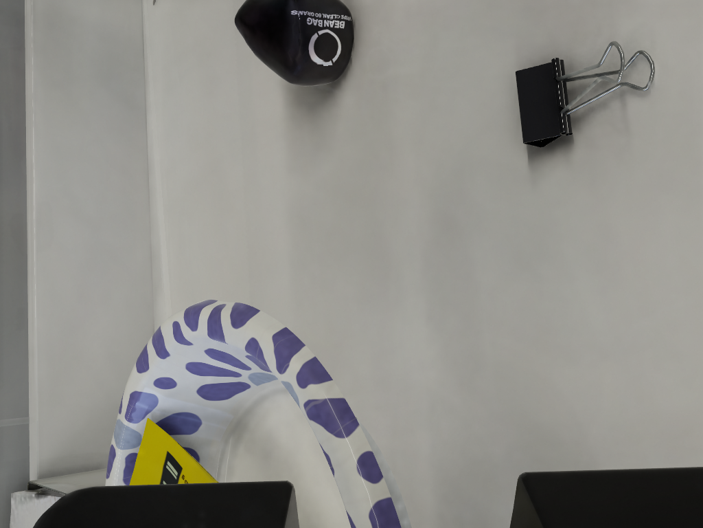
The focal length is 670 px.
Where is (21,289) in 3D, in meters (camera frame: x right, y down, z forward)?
(-0.280, 0.021, 0.570)

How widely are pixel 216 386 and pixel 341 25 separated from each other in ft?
0.824

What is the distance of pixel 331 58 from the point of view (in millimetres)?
394

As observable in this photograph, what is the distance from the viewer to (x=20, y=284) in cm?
57.0

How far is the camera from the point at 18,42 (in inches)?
23.70

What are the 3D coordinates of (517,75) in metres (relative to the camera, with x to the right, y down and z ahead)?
(0.072, -0.082, 0.291)

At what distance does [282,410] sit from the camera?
0.709ft

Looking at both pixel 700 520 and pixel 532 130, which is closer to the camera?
pixel 700 520

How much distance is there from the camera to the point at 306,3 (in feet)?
1.231

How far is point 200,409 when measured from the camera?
0.227 meters

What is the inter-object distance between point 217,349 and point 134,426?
54 mm

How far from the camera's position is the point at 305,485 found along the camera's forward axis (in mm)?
204

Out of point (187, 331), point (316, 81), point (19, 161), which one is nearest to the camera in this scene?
point (187, 331)

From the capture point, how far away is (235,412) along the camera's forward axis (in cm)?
22.9

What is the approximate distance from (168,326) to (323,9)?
24.7 cm

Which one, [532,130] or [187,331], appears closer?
[187,331]

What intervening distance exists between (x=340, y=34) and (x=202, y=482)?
0.914 feet
